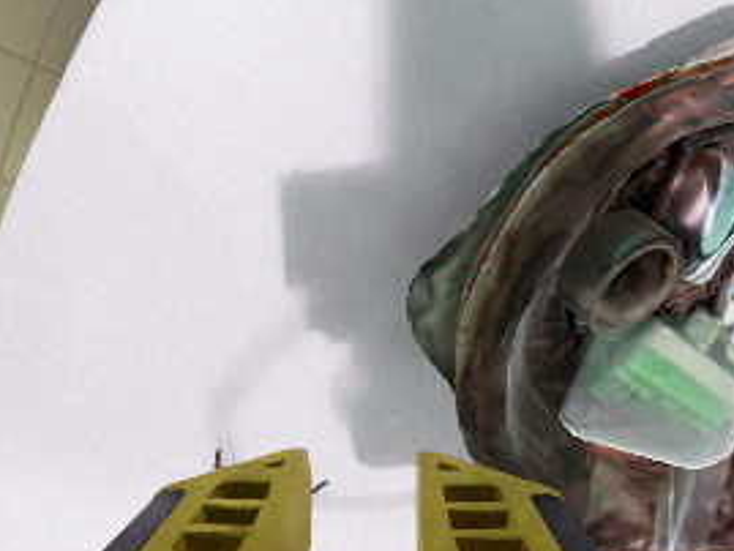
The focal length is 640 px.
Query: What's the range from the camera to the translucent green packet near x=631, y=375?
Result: 21.0 centimeters
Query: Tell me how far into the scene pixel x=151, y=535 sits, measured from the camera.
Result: 9.0 centimeters
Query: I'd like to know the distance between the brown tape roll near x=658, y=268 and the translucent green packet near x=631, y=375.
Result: 3.9 centimeters
